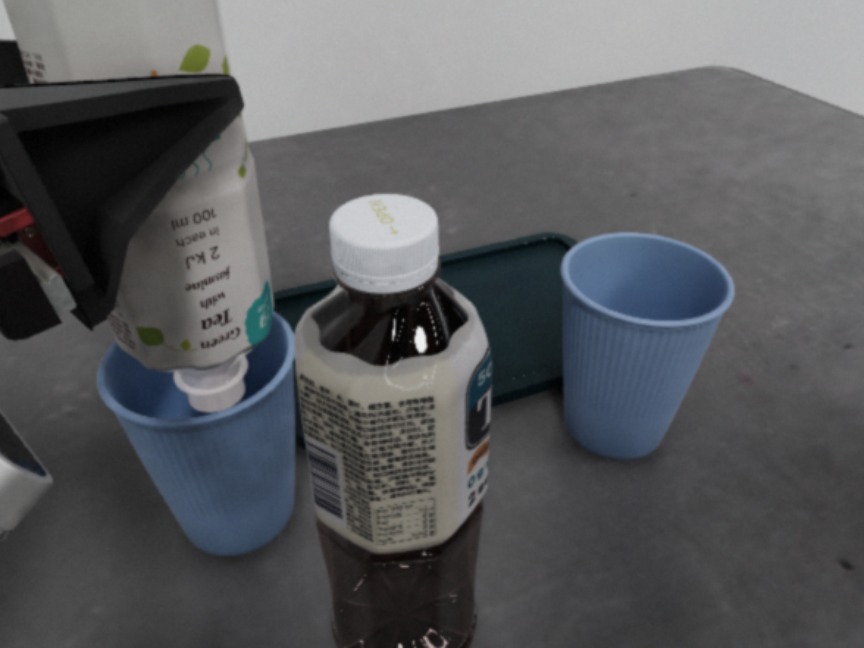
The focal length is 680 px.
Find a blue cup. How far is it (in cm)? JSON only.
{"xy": [635, 328], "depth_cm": 31.6}
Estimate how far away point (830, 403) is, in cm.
41.9
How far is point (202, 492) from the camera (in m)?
0.295
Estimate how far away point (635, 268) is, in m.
0.383
